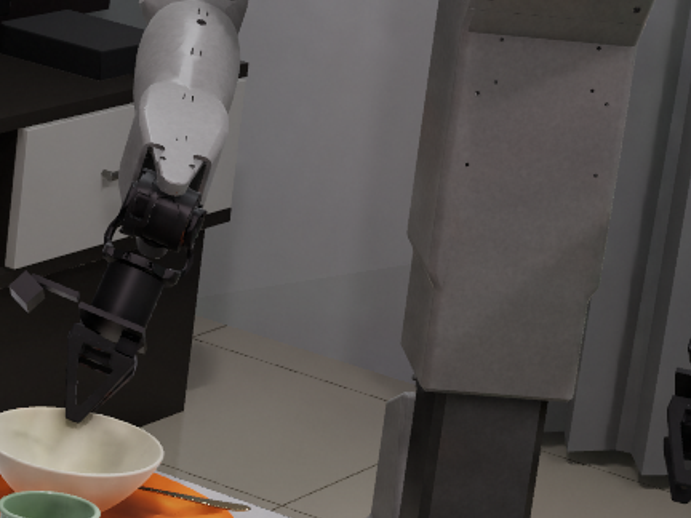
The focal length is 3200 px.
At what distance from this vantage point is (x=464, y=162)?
329.7 cm

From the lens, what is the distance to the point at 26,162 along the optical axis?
4873mm

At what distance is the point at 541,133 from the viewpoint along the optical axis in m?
3.299

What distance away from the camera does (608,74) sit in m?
3.290

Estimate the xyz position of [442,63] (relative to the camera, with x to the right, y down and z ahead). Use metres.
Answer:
(0.101, -0.204, 3.346)

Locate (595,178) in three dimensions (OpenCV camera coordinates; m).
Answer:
(0.259, -0.084, 3.321)

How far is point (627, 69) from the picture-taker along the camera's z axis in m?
3.291

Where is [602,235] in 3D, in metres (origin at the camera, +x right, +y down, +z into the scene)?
(0.267, -0.024, 3.341)

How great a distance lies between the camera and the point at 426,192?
337.4 cm

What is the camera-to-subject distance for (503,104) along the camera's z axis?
3.284 m

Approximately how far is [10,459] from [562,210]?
0.747m

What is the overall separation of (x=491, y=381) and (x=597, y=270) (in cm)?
16.1

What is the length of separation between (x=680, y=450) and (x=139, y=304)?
525 millimetres

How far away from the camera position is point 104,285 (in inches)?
118.52

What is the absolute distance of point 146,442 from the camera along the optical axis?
2.957m
